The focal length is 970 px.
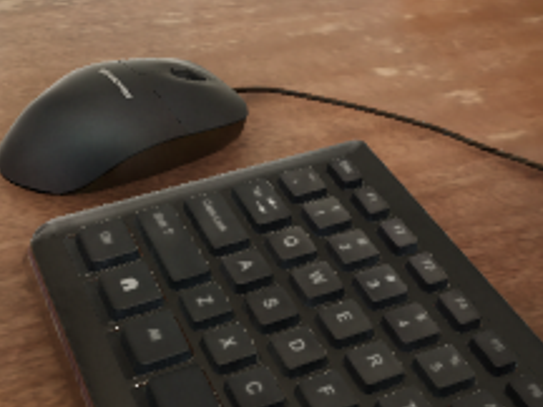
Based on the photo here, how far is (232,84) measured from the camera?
1.487 ft

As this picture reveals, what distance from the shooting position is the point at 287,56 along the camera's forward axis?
0.479m

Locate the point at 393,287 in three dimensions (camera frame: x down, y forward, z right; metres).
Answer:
(0.028, 0.323, 0.040)

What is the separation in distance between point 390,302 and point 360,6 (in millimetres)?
253

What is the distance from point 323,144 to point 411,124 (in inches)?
1.87

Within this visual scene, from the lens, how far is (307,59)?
480 millimetres

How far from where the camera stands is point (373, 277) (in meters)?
0.326

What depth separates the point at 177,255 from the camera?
1.080ft

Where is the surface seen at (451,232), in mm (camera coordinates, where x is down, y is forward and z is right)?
(11, 388, 71)

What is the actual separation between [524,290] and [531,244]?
0.028 metres

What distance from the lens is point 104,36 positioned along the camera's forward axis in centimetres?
47.2

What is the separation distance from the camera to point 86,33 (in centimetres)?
47.2

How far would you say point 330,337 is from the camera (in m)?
0.308

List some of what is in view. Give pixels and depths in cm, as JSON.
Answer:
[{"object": "black computer mouse", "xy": [119, 136], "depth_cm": 37.2}]
